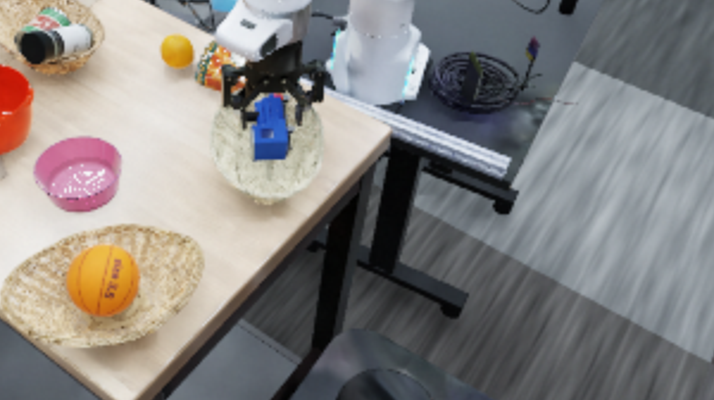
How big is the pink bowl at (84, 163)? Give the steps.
Actual size ≈ 11.8 cm
Edge pixels: (33, 175), (120, 175)
Size in the image = 120 - 33 = 87 px
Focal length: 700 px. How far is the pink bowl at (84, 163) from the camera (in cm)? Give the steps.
Distance = focal length * actual size / size in the image = 700 * 11.8 / 87 = 94.9 cm
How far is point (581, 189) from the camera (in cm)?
244.4
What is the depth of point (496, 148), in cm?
126.2
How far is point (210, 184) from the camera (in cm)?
102.1
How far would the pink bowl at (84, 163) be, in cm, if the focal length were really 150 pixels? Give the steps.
Distance = focal length * actual size / size in the image = 150 * 11.8 / 87 = 20.3 cm
